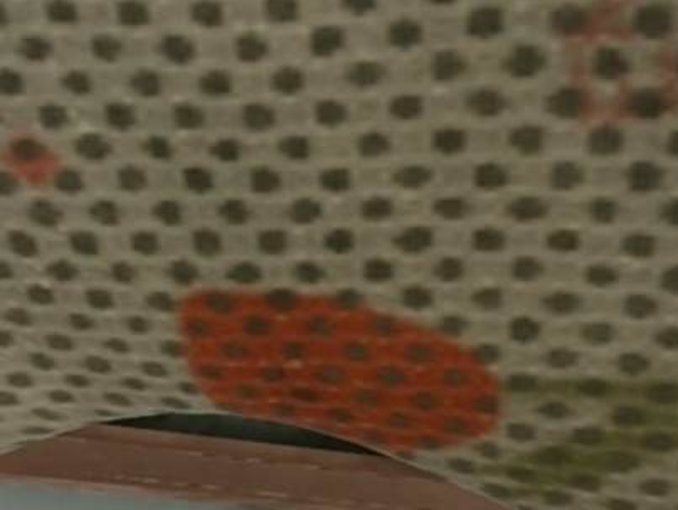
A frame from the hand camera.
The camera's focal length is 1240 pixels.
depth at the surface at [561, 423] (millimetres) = 88
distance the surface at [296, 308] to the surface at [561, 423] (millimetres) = 20
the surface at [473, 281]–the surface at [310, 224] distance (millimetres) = 12
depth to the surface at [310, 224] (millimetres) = 84
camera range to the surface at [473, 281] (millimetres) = 83
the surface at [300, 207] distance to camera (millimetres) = 83
